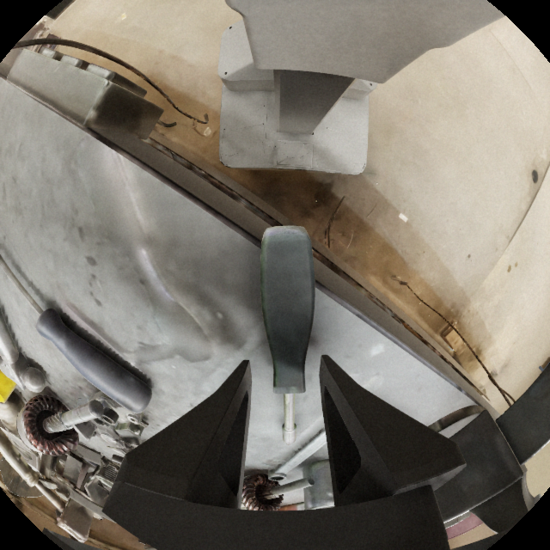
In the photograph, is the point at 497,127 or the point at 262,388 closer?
the point at 262,388

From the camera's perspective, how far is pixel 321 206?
102.2 cm

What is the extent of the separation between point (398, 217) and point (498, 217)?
0.787 metres

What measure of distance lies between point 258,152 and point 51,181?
2.362 ft

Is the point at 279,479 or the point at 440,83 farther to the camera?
the point at 440,83

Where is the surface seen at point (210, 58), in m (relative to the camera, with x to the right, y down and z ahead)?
(-0.290, -0.982, 0.739)

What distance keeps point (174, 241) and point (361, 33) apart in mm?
219

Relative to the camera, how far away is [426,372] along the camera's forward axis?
130 millimetres

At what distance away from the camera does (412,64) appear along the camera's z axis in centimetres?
70.3

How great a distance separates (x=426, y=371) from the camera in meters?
0.130

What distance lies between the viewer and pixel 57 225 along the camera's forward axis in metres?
0.095

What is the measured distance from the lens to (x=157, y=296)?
11.1cm

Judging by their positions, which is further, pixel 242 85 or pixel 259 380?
pixel 242 85

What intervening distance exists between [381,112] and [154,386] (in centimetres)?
120.8

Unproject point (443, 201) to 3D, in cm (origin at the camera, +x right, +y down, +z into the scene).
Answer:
(87.0, -37.9, 97.9)

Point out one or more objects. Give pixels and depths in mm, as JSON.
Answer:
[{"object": "dark handled screwdriver", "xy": [285, 286], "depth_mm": 84}, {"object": "cable", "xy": [137, 72], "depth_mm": 249}, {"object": "large gray armature", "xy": [55, 427], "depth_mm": 125}, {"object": "grey handled long screwdriver", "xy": [86, 365], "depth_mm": 110}]

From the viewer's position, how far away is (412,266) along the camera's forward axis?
112.5cm

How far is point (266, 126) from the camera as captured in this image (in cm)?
67.7
